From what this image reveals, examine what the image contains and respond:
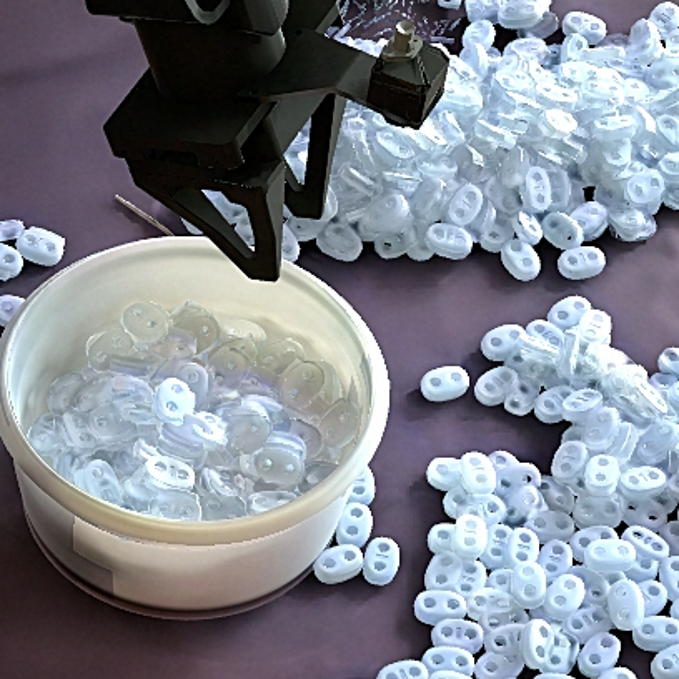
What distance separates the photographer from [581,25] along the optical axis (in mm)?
1725

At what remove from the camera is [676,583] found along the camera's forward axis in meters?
1.499

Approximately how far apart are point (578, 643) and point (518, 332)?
0.177 meters

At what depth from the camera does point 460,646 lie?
1.467 meters

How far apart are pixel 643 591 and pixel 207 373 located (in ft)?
0.699

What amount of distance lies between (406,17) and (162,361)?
0.300m

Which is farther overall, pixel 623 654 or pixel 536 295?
pixel 536 295

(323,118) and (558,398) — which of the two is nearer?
(323,118)

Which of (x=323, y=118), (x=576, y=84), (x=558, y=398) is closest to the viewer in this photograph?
(x=323, y=118)

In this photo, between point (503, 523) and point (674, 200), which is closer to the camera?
point (503, 523)

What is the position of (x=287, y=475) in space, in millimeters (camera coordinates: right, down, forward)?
(-22, 58, 1467)

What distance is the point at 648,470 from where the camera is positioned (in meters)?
1.530

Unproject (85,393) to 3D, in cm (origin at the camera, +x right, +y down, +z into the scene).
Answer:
(-11.0, 2.4, 149.0)

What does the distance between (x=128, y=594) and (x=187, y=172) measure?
0.184m

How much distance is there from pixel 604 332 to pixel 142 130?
280 mm

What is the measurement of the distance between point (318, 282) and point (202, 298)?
60mm

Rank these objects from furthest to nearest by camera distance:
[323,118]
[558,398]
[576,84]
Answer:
1. [576,84]
2. [558,398]
3. [323,118]

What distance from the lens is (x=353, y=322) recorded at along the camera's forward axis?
1.486 m

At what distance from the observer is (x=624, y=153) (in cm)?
164.6

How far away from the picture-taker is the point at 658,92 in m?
1.689

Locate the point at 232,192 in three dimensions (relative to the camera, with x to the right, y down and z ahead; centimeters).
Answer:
(-4.4, -6.1, 141.9)

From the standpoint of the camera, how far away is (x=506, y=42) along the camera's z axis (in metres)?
1.723

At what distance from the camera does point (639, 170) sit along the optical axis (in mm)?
1653
